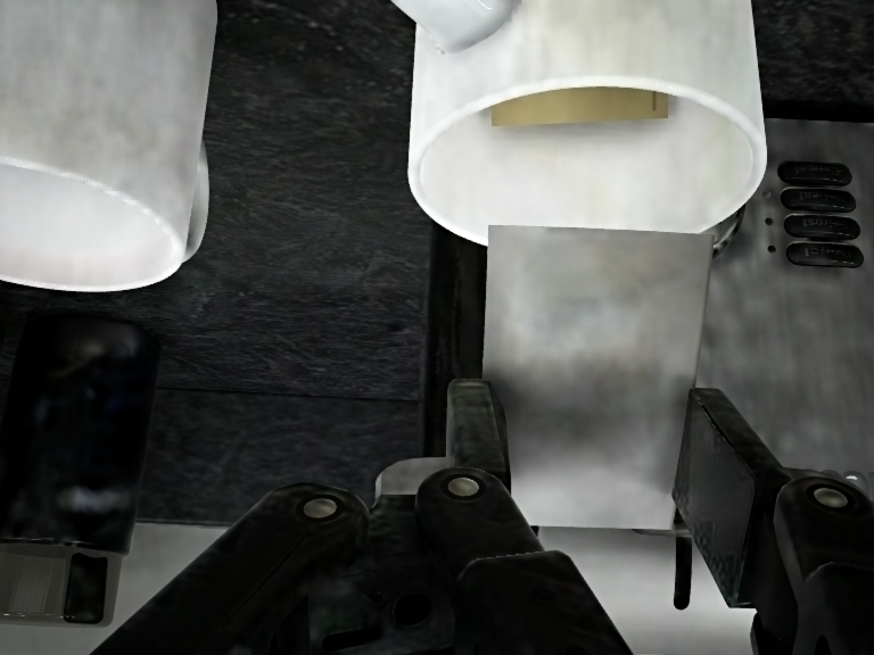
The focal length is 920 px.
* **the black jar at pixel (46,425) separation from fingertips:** 17.1 inches
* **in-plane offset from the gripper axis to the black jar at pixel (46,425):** left 9.5 inches; down 6.1 inches
